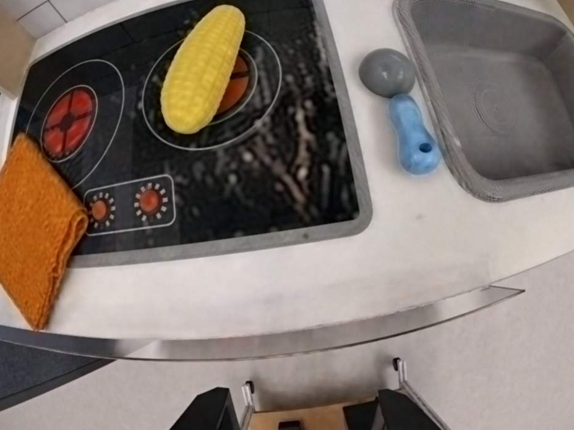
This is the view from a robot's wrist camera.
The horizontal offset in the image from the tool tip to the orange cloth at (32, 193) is 7.1 in left.
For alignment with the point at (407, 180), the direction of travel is right.
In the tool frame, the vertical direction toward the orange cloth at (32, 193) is up.
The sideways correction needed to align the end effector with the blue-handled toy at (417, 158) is 2.3 in right.
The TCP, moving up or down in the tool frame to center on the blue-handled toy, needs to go 3.5 in up.
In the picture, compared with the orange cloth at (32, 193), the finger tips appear lower.
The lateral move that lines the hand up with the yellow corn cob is 1.8 in left.
